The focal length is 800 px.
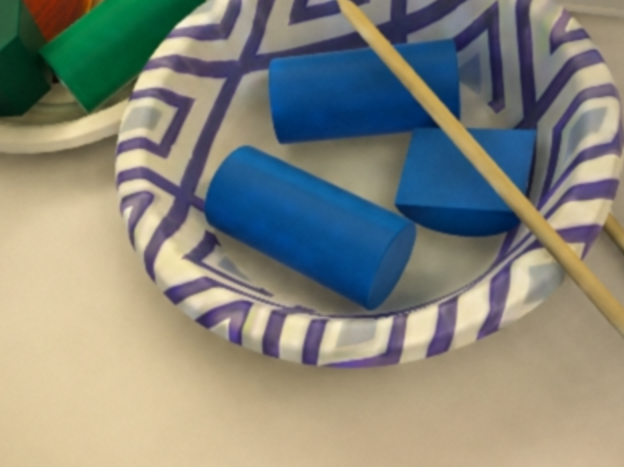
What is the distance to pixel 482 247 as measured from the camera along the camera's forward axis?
0.825 feet

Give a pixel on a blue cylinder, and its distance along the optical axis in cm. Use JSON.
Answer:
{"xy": [320, 218], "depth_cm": 23.3}

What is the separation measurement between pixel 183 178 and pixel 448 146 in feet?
0.282

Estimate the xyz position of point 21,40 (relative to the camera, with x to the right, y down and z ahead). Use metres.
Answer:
(-0.101, -0.067, 0.270)

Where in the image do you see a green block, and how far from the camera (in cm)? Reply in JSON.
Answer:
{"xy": [104, 35], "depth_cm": 27.9}

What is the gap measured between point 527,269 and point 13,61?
0.611ft

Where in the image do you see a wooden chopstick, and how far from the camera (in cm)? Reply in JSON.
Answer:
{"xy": [613, 309], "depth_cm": 20.4}

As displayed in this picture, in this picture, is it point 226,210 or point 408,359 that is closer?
point 408,359

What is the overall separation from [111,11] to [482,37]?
0.425 feet

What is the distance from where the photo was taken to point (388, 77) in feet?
0.837

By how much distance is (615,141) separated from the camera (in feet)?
0.738

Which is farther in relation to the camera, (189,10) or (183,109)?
(189,10)

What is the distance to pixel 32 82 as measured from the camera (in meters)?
0.292

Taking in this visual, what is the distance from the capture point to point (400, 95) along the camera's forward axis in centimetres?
25.5

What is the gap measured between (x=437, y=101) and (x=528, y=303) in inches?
2.28

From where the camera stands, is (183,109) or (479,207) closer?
(479,207)

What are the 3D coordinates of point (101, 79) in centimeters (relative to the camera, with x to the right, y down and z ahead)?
(-7.6, -5.6, 28.2)

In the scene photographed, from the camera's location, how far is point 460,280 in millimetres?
244

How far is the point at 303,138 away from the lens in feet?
0.880

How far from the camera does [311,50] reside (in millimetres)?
290
